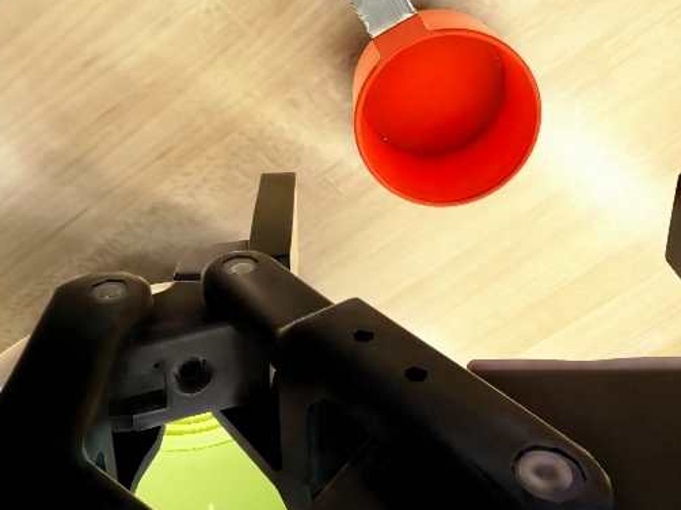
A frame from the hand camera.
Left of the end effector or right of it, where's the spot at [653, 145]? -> Right
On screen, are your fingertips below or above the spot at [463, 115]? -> Below
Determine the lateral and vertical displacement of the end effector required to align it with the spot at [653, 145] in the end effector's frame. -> 0.09 m right; 0.03 m down
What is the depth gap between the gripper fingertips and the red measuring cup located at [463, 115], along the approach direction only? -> About 0.08 m
